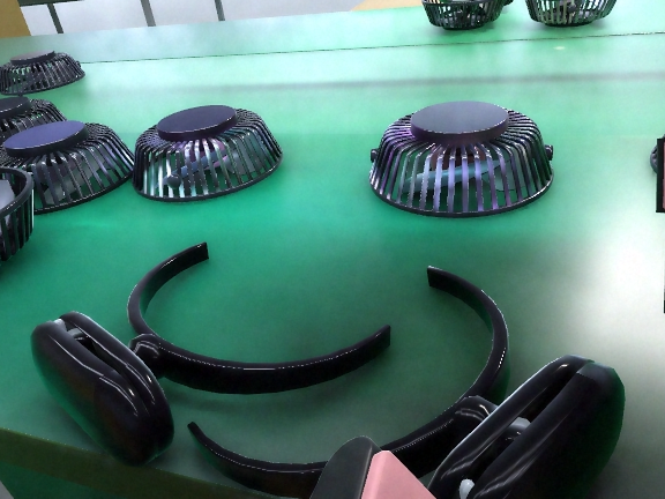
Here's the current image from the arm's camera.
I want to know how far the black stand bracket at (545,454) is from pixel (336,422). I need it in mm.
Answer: 100 mm.
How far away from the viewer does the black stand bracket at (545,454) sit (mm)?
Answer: 159 mm.
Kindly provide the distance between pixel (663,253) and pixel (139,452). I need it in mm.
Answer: 304 mm.
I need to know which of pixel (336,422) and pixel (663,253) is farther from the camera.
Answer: Pixel (663,253).
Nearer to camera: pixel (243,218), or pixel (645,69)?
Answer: Pixel (243,218).
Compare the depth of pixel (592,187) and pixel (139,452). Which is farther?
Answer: Pixel (592,187).
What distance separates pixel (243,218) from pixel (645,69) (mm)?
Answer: 511 mm.
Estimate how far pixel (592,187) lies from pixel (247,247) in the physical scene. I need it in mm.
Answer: 259 mm.
